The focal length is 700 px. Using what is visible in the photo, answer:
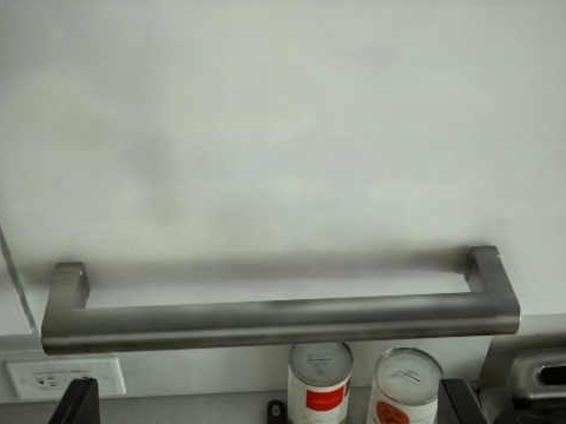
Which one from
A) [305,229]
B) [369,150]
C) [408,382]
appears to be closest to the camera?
[369,150]

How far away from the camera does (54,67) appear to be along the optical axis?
0.212 meters

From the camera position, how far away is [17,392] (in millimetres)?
817

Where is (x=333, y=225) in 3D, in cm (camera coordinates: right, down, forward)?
(1.9, 0.5, 26.4)

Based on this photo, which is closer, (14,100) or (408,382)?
(14,100)

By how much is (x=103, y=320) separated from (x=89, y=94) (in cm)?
8.0

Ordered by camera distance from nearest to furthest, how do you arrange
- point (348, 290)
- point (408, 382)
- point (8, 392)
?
point (348, 290)
point (408, 382)
point (8, 392)

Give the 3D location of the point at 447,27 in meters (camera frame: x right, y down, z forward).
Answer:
(0.050, -0.056, 0.212)

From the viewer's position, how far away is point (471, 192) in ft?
0.845

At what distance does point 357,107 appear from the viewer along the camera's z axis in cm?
22.9

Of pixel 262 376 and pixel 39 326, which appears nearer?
pixel 39 326

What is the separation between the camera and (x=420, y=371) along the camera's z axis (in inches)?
29.60

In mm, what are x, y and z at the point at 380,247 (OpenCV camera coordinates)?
(38, 14, 274)

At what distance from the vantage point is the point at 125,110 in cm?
22.4

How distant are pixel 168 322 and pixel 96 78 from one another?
0.288 ft

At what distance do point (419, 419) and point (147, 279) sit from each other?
53.9 centimetres

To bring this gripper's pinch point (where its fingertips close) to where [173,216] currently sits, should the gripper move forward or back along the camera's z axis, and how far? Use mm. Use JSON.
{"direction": "forward", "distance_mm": 63}

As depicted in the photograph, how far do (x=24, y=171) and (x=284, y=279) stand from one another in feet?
0.355

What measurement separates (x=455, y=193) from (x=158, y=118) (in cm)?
11.1

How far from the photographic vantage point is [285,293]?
28.8 cm

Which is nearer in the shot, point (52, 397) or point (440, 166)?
point (440, 166)

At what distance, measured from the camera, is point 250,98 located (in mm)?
224

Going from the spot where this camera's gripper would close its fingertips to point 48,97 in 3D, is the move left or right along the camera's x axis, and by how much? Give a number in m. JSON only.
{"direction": "left", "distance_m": 0.070}

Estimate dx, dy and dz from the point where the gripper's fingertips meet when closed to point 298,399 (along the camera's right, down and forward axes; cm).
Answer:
(2.1, 16.0, 57.5)

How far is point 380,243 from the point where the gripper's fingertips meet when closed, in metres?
0.096

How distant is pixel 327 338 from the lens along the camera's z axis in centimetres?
25.1

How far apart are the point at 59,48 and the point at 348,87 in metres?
0.090
